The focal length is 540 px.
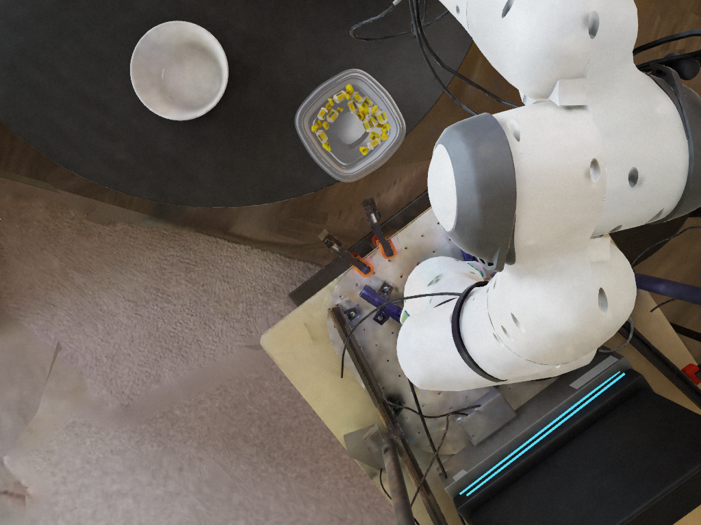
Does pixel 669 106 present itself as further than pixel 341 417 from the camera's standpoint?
No

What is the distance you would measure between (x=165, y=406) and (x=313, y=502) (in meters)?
0.61

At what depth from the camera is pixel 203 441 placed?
1.84 meters

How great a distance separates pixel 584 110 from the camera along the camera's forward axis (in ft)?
1.27

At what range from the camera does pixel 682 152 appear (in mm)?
381

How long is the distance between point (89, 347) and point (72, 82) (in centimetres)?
106.2

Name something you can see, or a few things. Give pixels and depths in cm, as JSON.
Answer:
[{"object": "lunchbox", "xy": [345, 132], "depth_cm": 101.8}, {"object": "bowl", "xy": [167, 71], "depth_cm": 97.9}]

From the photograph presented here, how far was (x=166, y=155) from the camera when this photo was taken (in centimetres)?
100.5

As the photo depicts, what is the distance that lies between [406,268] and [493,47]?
0.67 meters

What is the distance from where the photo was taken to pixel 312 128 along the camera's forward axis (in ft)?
3.30

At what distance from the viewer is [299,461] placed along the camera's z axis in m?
1.88

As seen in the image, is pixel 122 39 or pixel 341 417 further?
pixel 341 417

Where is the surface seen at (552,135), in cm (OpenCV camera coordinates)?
(14.0, -8.8, 37.7)

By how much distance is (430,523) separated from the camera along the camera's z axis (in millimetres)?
1145

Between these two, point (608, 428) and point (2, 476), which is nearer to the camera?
point (608, 428)

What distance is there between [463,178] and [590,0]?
13.9 cm

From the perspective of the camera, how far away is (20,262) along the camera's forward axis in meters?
1.73

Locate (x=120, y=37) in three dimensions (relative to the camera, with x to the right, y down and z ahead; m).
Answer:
(-0.412, -0.405, 0.975)
